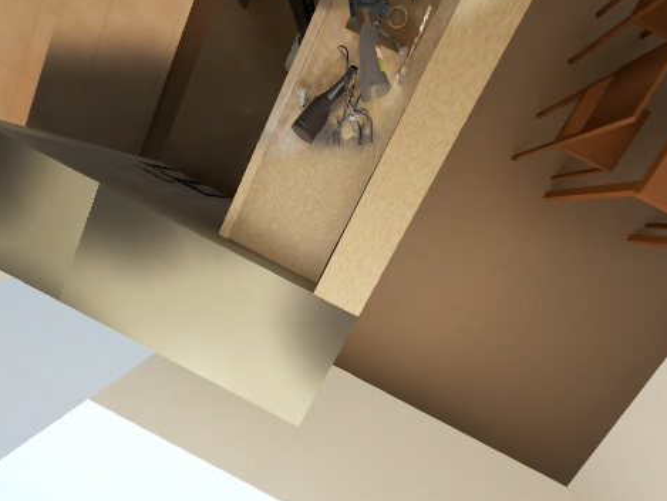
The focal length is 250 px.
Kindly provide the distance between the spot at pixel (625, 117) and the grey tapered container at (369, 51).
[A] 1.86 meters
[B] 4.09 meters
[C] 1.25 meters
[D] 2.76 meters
[C] 1.25 meters

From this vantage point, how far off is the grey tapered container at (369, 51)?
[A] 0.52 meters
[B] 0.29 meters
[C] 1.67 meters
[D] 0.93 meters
[D] 0.93 meters

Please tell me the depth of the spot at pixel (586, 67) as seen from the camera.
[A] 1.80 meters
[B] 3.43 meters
[A] 1.80 meters

